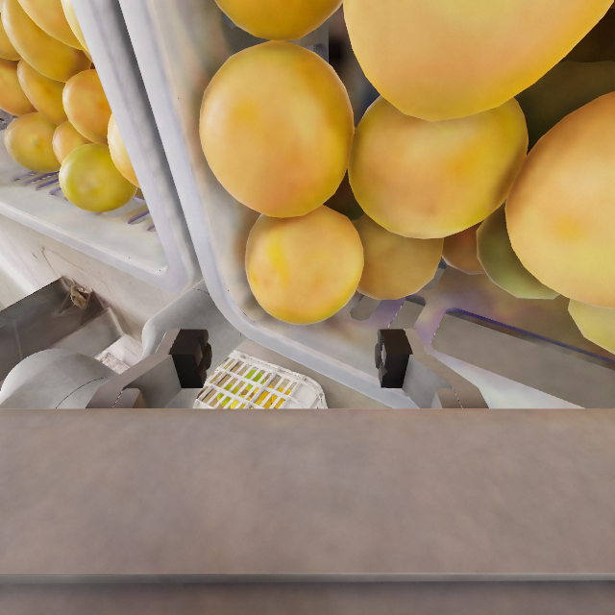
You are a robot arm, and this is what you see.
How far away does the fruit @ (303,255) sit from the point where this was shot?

15.6 cm or so.

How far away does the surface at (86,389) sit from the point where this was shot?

36.7 cm or so.

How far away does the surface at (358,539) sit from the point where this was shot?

6.7 cm or so.

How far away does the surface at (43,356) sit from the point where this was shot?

41.1 cm or so.

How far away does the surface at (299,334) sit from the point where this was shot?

19.1 cm or so.

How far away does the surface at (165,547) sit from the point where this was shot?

6.6 cm or so.

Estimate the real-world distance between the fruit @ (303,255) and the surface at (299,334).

About 5.2 cm.

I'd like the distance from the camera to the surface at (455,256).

Close to 19.3 cm.

